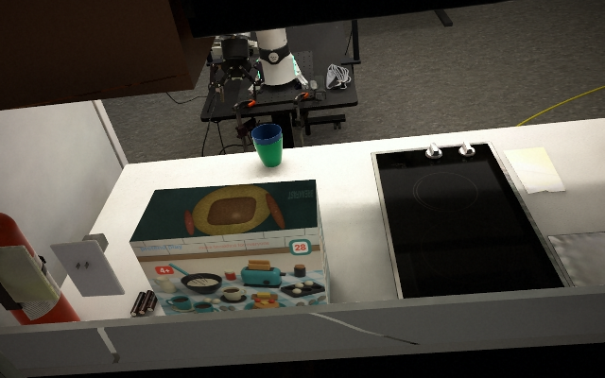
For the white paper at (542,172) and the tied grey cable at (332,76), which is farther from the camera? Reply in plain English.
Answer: Between the white paper at (542,172) and the tied grey cable at (332,76), the one lying at greater depth is the tied grey cable.
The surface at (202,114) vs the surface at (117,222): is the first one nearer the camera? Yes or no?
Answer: no
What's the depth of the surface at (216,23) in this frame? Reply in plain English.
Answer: The distance from the camera to the surface at (216,23) comes out to 45.9 cm.
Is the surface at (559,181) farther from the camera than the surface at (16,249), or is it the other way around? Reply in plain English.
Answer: Comparing the surface at (559,181) with the surface at (16,249), the object at greater depth is the surface at (559,181).
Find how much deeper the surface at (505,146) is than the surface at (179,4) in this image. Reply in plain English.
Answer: The surface at (505,146) sits deeper in the scene than the surface at (179,4), by 71.1 cm.
